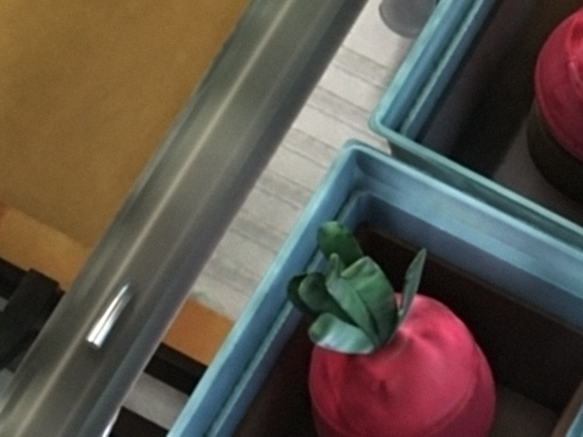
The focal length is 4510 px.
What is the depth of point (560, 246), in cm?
124.1
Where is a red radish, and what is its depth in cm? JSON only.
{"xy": [415, 388], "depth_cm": 121.2}
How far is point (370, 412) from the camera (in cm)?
121.4
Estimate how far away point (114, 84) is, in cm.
156.5
